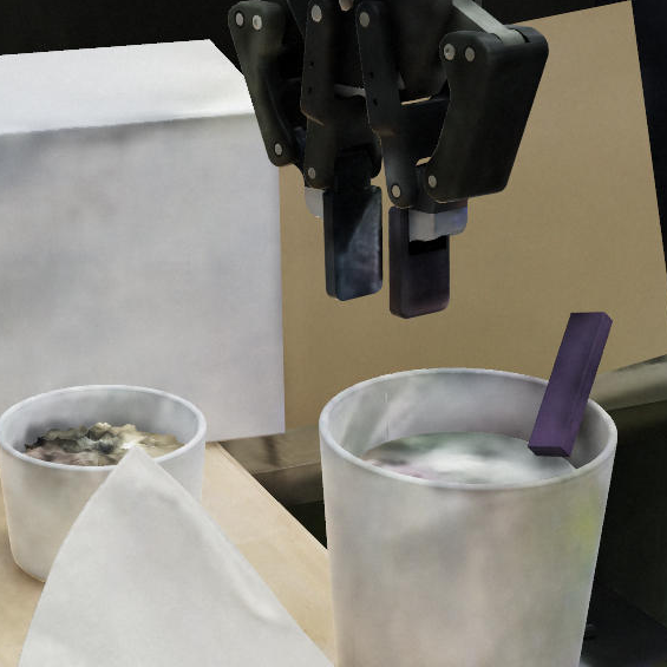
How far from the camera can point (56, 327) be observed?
3.778 ft

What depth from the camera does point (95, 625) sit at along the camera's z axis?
81.5cm

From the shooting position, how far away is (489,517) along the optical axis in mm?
873

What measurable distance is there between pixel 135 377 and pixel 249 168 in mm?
105

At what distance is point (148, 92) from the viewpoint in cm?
116.5

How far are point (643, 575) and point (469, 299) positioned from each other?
0.538 m

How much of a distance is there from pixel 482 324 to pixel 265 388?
2.030 feet

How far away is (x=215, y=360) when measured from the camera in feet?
3.868

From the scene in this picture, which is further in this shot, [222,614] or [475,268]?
[475,268]

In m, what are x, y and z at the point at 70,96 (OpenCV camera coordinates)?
(-0.113, -0.102, 1.159)

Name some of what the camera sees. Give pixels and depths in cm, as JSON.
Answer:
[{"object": "purple block", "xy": [593, 331], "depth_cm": 94.1}]

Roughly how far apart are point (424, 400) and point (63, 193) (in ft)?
0.779

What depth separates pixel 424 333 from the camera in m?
1.780

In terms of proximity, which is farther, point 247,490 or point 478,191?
point 247,490

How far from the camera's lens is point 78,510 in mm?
1042

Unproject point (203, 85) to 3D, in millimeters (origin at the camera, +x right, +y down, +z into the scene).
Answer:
(-56, -108, 1175)

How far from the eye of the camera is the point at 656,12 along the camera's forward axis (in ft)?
6.840

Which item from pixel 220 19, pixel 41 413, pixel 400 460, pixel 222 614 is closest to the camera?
pixel 222 614
